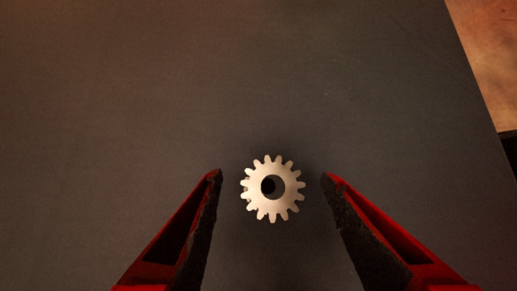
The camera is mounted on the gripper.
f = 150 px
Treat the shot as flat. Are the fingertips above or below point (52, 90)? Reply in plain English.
In the shot, the fingertips are below point (52, 90).
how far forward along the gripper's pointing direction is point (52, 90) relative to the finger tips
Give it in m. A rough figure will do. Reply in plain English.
Roughly 0.10 meters ahead of the tips.
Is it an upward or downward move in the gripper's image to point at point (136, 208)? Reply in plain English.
Shift down.
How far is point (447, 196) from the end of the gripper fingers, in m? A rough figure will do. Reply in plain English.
Estimated at 0.18 meters.
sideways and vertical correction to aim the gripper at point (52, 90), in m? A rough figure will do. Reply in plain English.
0.24 meters left and 0.05 meters up.
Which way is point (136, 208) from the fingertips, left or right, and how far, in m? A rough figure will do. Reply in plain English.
Looks like 0.12 meters left.
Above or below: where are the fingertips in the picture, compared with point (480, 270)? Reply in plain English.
In the picture, the fingertips are above point (480, 270).
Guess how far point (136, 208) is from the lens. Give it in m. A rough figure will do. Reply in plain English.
It's 0.14 meters away.
